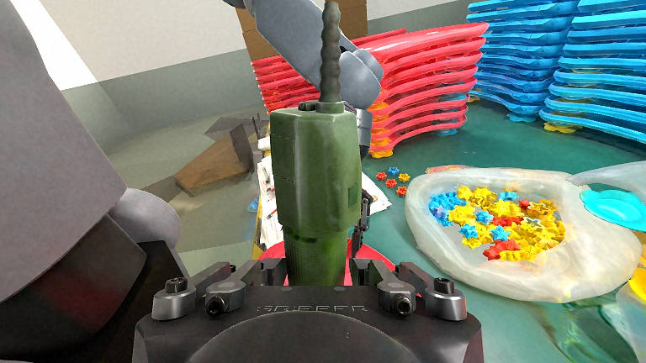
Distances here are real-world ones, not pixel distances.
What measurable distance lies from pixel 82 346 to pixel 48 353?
0.02 metres

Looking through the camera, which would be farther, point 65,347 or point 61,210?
point 65,347

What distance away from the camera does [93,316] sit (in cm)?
21.2

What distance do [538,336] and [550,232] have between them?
14.8cm

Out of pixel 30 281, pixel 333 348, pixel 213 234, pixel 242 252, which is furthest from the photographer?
pixel 213 234

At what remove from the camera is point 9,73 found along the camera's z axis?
157 mm

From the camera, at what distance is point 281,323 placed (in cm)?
3.2

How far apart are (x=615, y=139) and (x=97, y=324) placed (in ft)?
3.34

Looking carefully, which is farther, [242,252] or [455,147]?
[242,252]

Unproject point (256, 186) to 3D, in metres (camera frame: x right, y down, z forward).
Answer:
(-0.605, 0.042, 1.975)

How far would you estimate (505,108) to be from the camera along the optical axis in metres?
0.77

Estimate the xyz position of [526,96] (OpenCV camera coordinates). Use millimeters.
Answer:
(590, -248, 626)

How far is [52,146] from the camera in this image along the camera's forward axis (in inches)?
6.93

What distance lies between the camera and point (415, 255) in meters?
0.38

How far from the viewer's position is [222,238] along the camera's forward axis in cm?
150.1

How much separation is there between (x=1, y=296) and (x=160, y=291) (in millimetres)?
189

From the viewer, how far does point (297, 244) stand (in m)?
0.12
